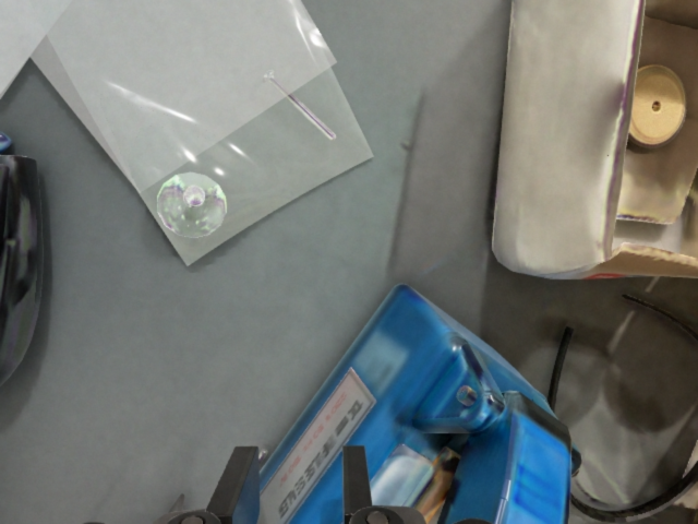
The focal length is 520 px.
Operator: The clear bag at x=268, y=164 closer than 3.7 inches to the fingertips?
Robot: No
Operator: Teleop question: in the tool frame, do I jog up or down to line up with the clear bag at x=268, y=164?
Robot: Up
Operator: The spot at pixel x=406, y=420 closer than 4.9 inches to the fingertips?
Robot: Yes
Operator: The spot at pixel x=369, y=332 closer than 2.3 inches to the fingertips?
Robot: No
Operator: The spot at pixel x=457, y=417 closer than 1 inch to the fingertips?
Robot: No
